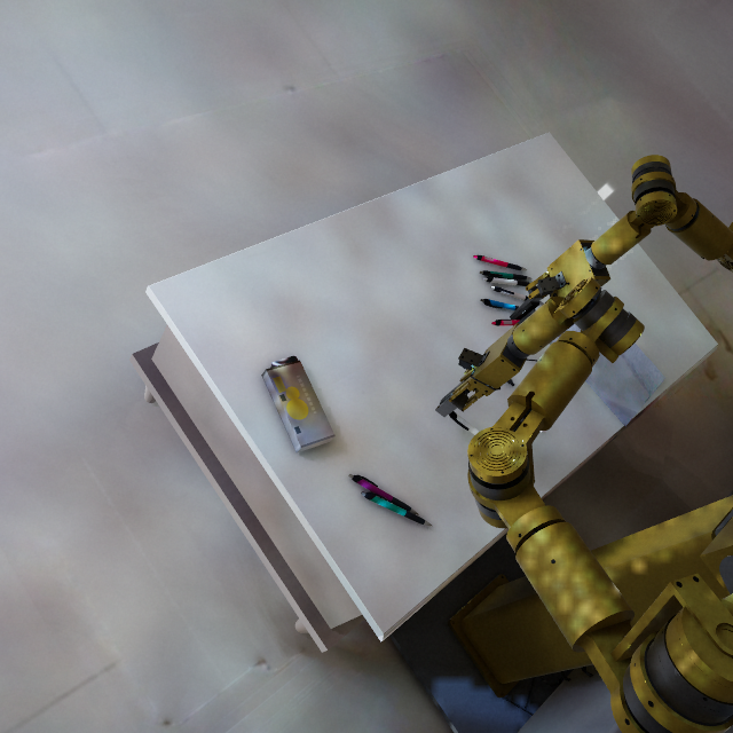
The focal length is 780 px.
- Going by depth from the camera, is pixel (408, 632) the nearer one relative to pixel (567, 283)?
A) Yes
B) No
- B
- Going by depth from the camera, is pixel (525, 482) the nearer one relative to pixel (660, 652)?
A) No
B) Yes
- A
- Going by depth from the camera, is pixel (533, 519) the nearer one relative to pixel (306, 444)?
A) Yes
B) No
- A
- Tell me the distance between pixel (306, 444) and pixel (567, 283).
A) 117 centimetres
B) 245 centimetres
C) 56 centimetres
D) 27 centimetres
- C
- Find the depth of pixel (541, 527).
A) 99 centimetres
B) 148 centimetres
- A
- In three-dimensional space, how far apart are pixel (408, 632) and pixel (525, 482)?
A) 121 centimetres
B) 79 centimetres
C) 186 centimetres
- B
